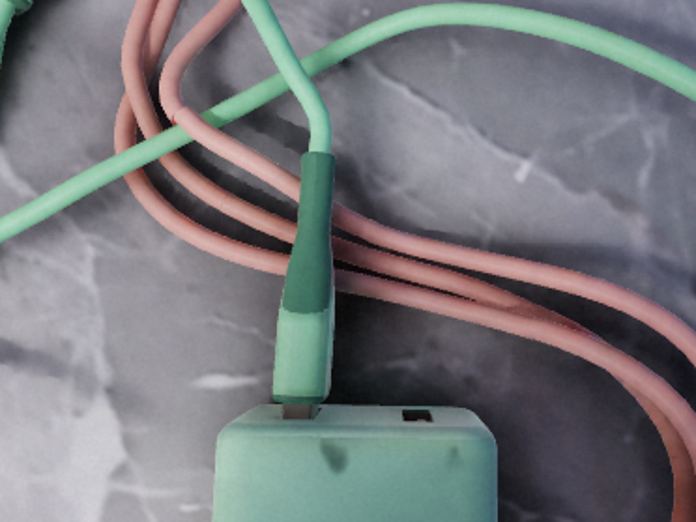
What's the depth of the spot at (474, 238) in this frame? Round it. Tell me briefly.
12 cm, roughly.
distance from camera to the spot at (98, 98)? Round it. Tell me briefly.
Looks like 12 cm.
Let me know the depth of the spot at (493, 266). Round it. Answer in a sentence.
It's about 11 cm away.
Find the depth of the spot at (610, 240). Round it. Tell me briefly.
Somewhere near 11 cm.
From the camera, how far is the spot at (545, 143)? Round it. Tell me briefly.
About 12 cm.
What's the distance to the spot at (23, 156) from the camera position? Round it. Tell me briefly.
About 12 cm from the camera.
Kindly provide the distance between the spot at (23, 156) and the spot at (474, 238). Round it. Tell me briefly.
9 cm
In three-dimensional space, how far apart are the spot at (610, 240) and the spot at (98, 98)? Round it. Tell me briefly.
Close to 10 cm.
